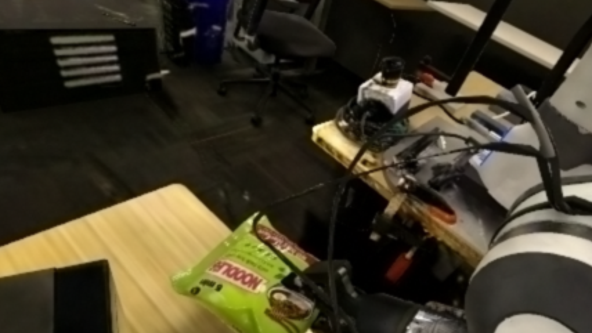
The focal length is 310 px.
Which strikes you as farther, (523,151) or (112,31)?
(112,31)

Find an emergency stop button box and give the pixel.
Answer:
[389, 94]

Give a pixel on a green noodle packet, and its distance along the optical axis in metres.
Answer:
(241, 300), 0.360 metres

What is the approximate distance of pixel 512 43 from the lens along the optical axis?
1.367m

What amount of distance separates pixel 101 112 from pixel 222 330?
175.0 cm

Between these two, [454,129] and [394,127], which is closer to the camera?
[394,127]

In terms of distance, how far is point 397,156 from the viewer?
50.5 cm

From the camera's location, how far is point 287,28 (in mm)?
1904

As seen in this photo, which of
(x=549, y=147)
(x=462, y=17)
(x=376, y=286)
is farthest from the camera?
(x=462, y=17)

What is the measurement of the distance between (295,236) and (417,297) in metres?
0.738

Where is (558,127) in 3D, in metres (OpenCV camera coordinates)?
(0.343, -0.050, 0.366)

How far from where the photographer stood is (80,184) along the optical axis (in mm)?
1476

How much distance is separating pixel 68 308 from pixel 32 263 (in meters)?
0.364

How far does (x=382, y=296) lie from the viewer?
0.290 metres

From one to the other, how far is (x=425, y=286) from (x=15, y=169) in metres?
1.640

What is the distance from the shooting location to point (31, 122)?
1719mm

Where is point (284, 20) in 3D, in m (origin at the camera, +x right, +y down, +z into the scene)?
(-0.022, -0.833, 2.005)

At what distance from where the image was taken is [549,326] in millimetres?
128

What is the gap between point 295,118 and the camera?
2.274 metres
